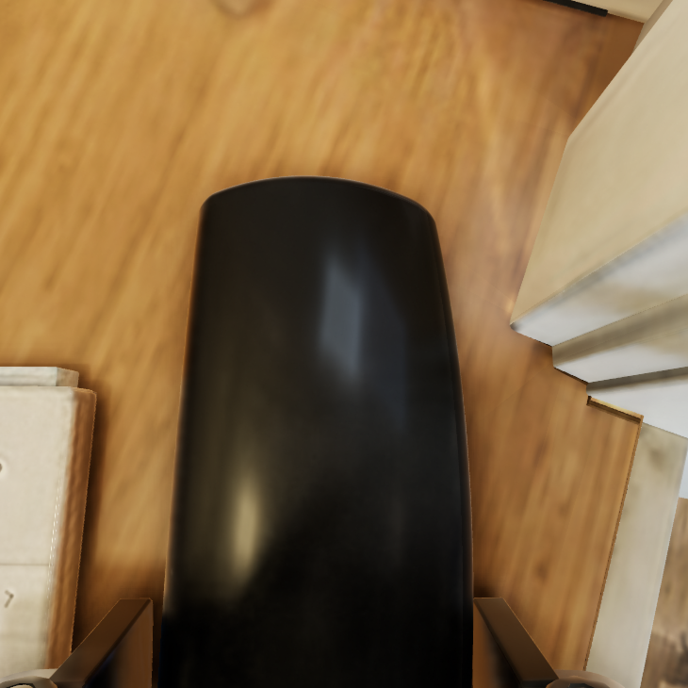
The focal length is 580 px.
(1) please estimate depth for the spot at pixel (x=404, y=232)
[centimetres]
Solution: 13.0 centimetres
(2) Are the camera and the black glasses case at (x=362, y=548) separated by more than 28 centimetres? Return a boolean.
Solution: False
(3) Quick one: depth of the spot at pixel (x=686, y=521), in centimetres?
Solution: 86.3 centimetres
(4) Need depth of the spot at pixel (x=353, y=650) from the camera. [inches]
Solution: 4.4 inches
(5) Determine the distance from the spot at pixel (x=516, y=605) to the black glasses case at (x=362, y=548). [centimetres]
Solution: 4.8 centimetres
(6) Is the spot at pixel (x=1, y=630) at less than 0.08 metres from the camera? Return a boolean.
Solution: False
